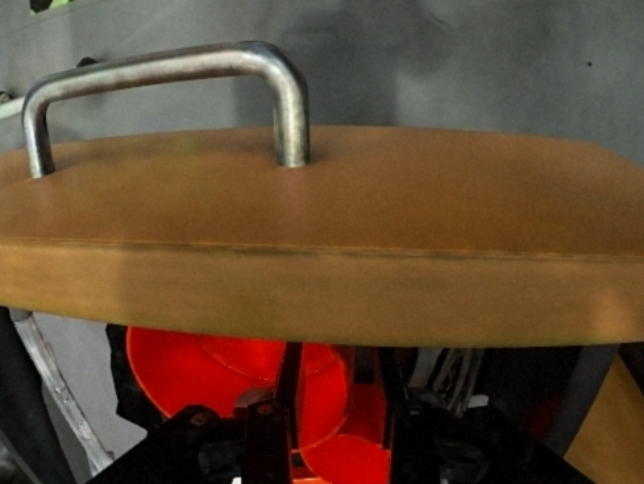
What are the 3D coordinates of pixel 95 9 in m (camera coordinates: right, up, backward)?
(-0.550, 0.556, -0.783)

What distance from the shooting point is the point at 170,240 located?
0.227 ft

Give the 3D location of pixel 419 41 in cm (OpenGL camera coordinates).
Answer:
(19.2, 40.2, -74.5)

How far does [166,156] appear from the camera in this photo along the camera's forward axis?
13.0cm

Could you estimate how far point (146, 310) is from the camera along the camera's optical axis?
75mm

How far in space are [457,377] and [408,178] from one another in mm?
117

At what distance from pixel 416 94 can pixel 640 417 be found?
0.719 meters

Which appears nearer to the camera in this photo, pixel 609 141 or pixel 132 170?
pixel 132 170

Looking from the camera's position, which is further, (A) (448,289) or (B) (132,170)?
(B) (132,170)

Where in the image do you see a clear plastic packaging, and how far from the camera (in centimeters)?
[33, 339], 16.1 centimeters

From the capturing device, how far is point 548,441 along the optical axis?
0.110 m

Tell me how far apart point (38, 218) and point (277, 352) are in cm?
13.0

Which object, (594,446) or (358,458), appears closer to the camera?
(358,458)

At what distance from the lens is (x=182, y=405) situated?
16.6cm

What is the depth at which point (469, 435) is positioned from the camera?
3.86 inches

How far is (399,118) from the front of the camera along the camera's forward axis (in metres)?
0.819

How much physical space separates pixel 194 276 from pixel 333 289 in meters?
0.025

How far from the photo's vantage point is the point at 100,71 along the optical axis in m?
0.103
